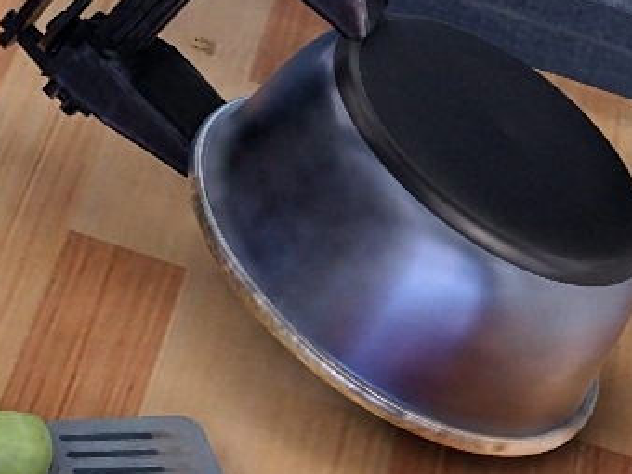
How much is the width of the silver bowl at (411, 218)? I'd estimate 11.1 centimeters.
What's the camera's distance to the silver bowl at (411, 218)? Maybe 82.0 centimeters.
